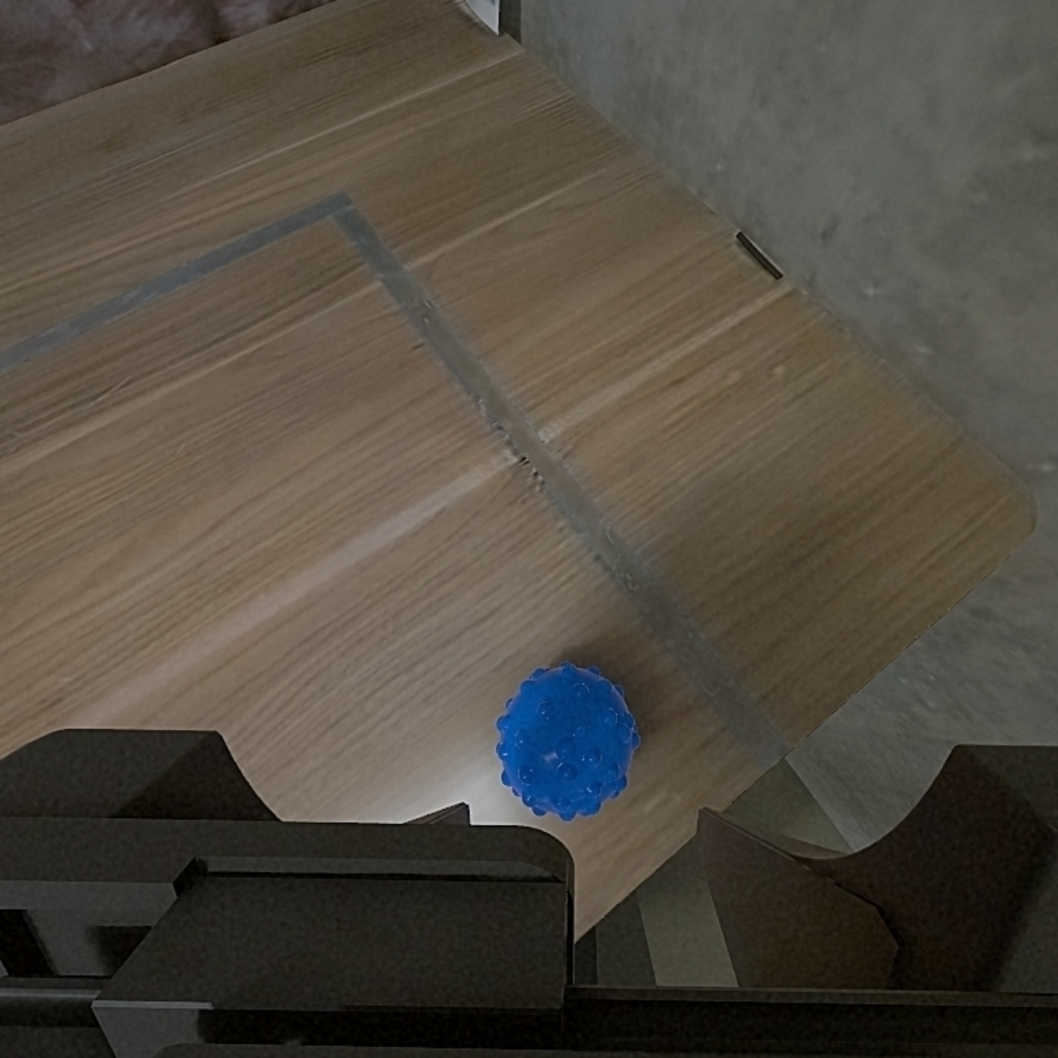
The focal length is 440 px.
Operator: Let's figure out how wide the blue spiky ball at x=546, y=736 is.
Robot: about 6.1 cm
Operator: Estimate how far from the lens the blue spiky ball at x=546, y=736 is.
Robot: about 17.0 cm
